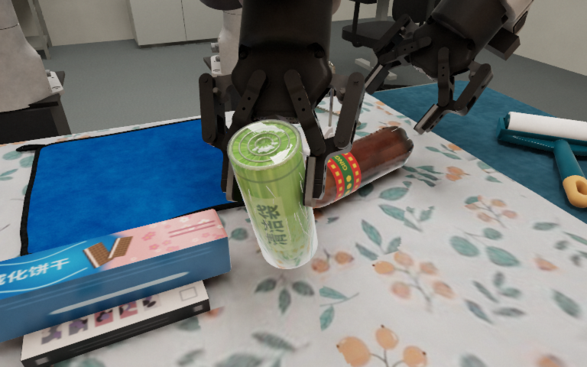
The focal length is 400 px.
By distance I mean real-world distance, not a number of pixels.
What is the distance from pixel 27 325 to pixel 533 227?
0.543 meters

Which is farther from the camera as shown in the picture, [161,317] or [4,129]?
[4,129]

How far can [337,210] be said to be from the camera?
1.671 feet

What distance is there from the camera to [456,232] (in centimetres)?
47.6

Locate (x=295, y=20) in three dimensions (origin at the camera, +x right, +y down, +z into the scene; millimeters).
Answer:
(1, -121, 292)

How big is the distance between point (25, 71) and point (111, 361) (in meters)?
0.661

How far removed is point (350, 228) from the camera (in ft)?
1.573

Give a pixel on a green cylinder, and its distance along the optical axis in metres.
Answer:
[261,163], 0.272 metres

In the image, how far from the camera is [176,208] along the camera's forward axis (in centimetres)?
50.0

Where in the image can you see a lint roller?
[563,144]

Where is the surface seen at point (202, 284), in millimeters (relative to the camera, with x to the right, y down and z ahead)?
(-88, 97, 380)

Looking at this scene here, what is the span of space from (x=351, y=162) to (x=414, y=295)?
17.9 centimetres

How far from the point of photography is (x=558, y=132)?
637 millimetres

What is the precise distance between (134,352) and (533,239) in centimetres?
44.7

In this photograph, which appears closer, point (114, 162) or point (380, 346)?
point (380, 346)

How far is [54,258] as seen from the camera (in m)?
0.343

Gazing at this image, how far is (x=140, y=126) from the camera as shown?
27.86 inches

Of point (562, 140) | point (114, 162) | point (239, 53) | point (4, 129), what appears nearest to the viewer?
point (239, 53)

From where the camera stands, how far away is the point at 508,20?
465 millimetres
